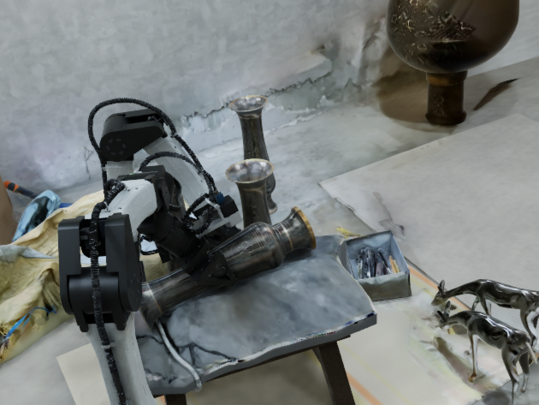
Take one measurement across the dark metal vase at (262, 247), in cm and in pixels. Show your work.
True span ≈ 9.0 cm
Opposite edges: (251, 224), (273, 268)
Span in the image = √((273 - 251)² + (268 - 224)²) = 49 px
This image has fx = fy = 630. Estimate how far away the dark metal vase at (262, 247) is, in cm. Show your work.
Distance from the camera = focal length · true span / span in the image = 630 · 9.0 / 49 = 115.7 cm
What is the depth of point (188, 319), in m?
1.118
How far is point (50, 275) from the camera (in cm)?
155.3
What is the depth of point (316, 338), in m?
1.101
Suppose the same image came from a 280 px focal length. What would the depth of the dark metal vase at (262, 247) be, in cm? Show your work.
Distance from the camera = focal length · true span / span in the image = 280 · 9.0 / 49 = 51.4 cm
